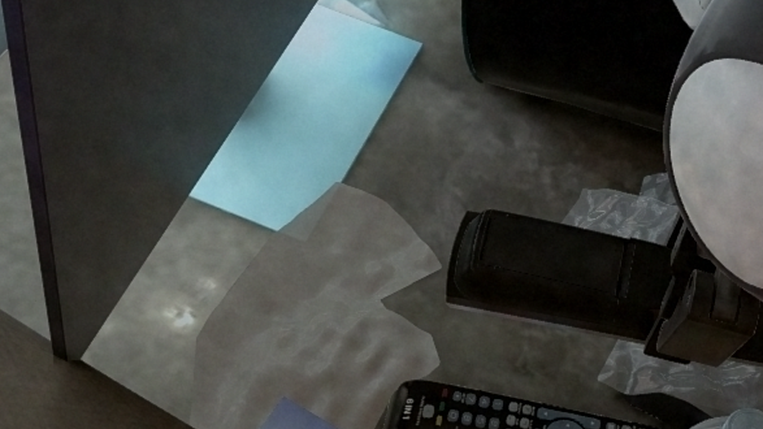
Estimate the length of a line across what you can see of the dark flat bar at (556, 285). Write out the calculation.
Real size: about 4.7 cm
Opposite edges: (549, 326), (569, 225)
Size in pixels = sqrt((569 - 549)^2 + (326 - 225)^2) = 103 px
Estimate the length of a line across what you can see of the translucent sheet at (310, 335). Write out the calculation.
Real size: about 13.1 cm
Opposite edges: (244, 270), (384, 408)
Size in pixels = sqrt((384 - 244)^2 + (408 - 270)^2) = 197 px
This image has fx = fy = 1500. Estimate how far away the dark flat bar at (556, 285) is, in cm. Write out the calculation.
Depth = focal length * real size / size in pixels = 1500 * 4.7 / 103 = 68.4 cm
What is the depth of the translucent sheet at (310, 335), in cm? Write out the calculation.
Depth = focal length * real size / size in pixels = 1500 * 13.1 / 197 = 99.7 cm
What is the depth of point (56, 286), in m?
0.741
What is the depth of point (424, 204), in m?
1.024
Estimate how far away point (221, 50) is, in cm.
82.3
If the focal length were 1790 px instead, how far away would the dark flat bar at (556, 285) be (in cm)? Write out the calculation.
Depth = focal length * real size / size in pixels = 1790 * 4.7 / 103 = 81.7 cm
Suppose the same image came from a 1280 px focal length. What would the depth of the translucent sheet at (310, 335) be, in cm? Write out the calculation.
Depth = focal length * real size / size in pixels = 1280 * 13.1 / 197 = 85.1 cm
